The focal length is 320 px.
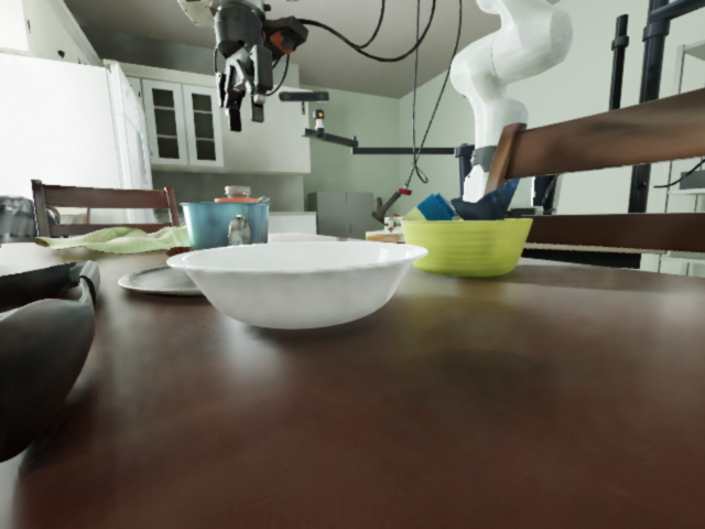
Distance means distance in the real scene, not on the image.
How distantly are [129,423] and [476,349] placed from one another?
0.117 metres

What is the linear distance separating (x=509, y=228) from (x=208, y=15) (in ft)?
1.964

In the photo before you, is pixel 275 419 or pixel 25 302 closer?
pixel 275 419

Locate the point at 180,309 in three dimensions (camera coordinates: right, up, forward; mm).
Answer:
(-106, -27, 198)

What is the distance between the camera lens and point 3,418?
63 mm

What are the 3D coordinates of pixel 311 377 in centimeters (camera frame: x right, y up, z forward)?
(-1.4, -3.8, 10.9)

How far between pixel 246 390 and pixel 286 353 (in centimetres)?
2.9

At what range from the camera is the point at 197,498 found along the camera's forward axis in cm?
6.2

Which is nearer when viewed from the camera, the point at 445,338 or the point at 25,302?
the point at 445,338

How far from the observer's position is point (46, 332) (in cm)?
8.1

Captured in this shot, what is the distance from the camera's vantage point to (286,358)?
0.124 metres

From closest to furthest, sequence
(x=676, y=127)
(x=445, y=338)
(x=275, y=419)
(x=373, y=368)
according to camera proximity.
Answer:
1. (x=275, y=419)
2. (x=373, y=368)
3. (x=445, y=338)
4. (x=676, y=127)

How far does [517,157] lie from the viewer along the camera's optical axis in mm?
484

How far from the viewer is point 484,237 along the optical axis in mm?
261

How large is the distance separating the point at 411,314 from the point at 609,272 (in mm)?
230

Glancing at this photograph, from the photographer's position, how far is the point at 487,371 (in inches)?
4.35

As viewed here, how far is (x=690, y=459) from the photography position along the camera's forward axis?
70 mm
